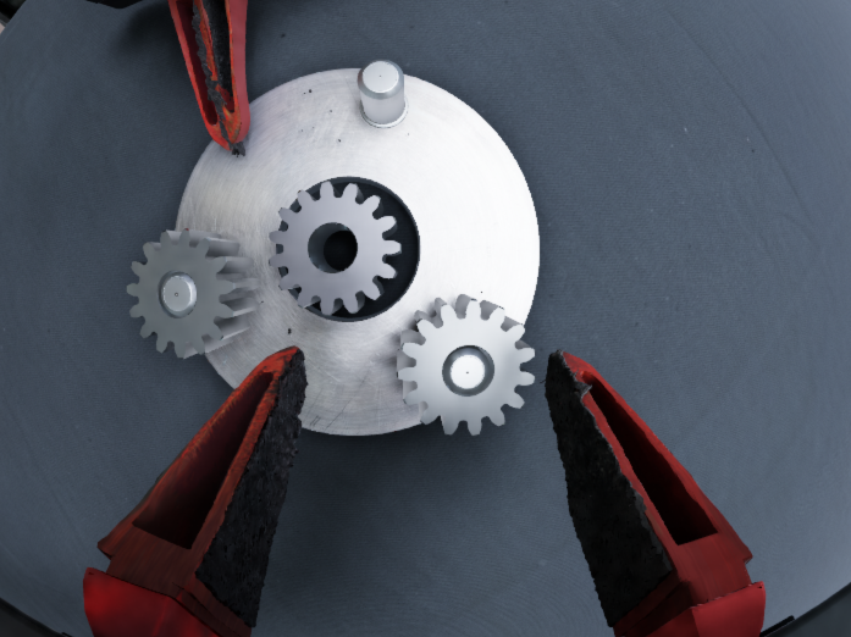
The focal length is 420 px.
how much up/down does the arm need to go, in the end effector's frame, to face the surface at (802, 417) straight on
down 6.9 cm
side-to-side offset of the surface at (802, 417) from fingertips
right 23.0 cm
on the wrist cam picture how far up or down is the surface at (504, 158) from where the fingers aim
up 4.0 cm
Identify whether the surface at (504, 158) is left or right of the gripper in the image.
right
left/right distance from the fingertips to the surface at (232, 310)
left 5.8 cm
